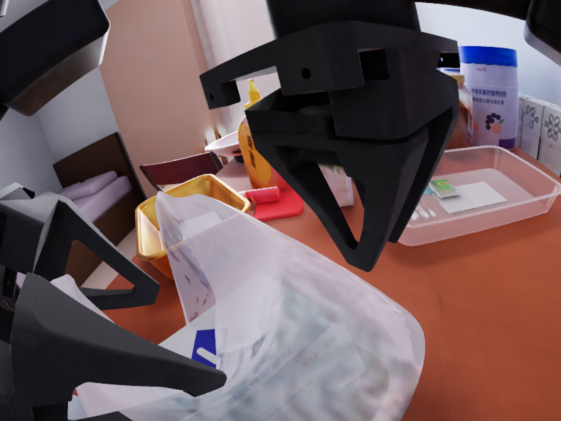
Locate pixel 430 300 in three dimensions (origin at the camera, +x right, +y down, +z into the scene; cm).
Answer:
(12.0, 7.2, 17.7)

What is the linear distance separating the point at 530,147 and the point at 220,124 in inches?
71.75

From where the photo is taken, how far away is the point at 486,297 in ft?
0.514

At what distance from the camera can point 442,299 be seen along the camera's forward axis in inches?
6.82

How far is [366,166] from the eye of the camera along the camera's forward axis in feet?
0.225

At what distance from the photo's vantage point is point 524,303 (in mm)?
135

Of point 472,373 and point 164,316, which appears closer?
point 472,373

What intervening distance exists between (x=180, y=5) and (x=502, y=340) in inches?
81.42

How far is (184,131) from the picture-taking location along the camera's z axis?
179.6cm

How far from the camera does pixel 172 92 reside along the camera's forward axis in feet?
5.392

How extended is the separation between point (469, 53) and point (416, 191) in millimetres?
441

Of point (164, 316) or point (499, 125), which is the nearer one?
point (164, 316)

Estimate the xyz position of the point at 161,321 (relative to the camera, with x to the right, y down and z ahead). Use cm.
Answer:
(-11.6, 10.8, 22.1)

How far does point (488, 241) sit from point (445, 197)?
0.088 metres

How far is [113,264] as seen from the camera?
123 millimetres

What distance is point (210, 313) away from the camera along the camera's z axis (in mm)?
160

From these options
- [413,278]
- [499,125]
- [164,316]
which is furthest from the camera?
[499,125]
